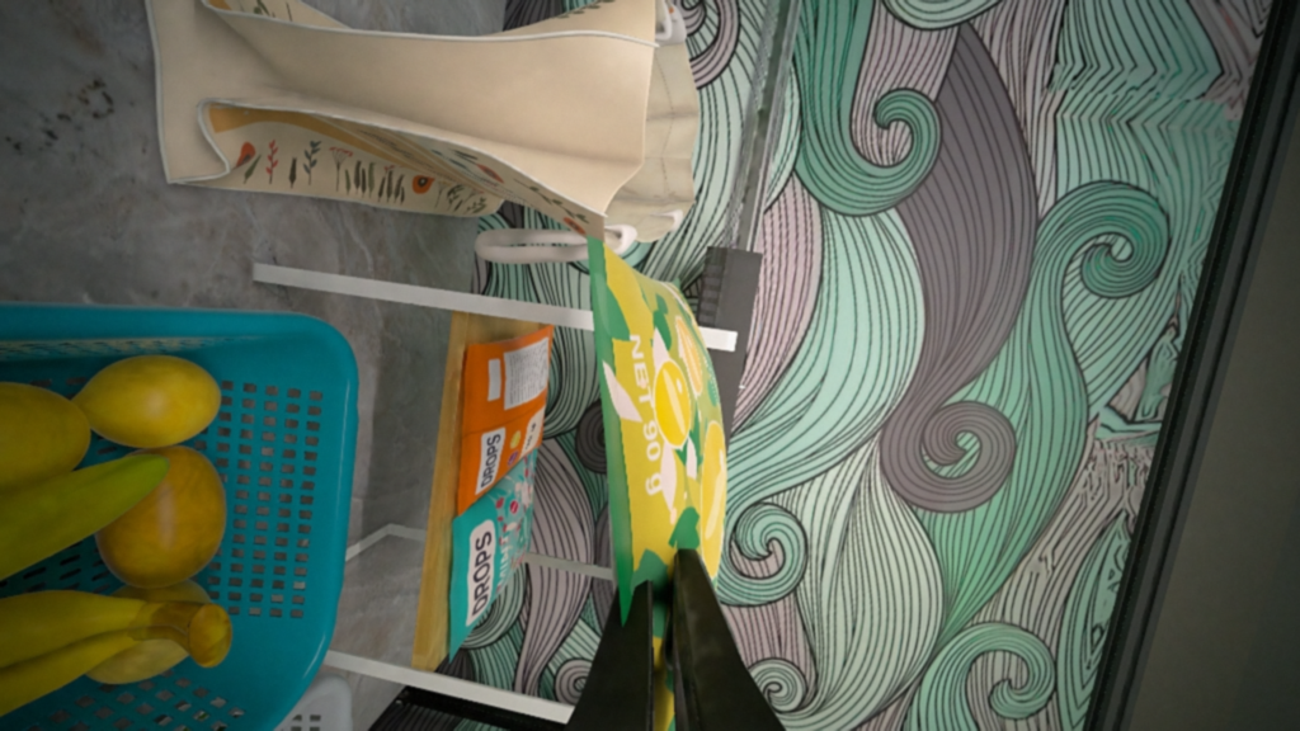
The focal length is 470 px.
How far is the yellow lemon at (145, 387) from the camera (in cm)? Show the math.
Actual span ≈ 5.1 cm
Opposite edges: (145, 355), (145, 447)
Apparent span = 447 - 355 = 92 px
Depth = focal length * actual span / apparent span = 470 * 5.1 / 92 = 26.1 cm
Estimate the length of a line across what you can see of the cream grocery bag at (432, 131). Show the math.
Actual span ≈ 42.8 cm
Opposite edges: (157, 131), (696, 131)
Apparent span = 696 - 157 = 539 px
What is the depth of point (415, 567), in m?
0.648
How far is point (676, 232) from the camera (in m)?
0.670
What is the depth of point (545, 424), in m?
0.714
